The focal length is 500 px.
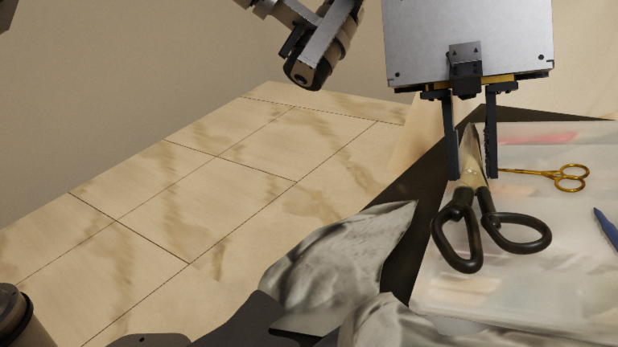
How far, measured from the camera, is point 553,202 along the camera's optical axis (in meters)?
0.455

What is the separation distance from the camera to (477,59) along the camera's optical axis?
0.441 meters

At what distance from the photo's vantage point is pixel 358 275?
0.455 meters

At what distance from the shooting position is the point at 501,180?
0.500 meters

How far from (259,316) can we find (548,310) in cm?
22.8

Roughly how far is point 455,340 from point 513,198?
0.181 m

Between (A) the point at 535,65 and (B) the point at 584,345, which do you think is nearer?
(B) the point at 584,345

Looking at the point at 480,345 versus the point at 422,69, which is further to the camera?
the point at 422,69

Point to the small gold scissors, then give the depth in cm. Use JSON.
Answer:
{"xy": [545, 173], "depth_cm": 48.7}

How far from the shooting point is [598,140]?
51.8 cm

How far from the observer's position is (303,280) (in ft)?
1.548

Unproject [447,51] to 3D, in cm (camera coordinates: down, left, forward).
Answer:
(-11.0, -12.4, 45.0)

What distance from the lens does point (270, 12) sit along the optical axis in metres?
0.688

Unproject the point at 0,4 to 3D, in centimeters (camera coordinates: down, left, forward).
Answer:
(-20.0, 36.5, 59.4)

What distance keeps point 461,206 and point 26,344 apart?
678 millimetres

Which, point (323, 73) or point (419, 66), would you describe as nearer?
point (419, 66)

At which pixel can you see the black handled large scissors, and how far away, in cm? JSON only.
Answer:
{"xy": [467, 189], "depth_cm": 44.6}

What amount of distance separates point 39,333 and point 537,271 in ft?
2.405

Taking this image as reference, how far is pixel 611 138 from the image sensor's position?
1.694ft
